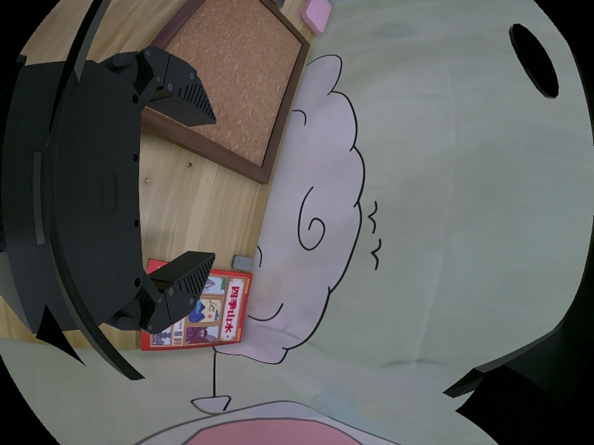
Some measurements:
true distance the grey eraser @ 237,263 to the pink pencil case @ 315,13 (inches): 26.9
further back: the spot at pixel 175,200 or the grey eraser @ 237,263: grey eraser @ 237,263
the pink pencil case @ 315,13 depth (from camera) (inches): 17.1
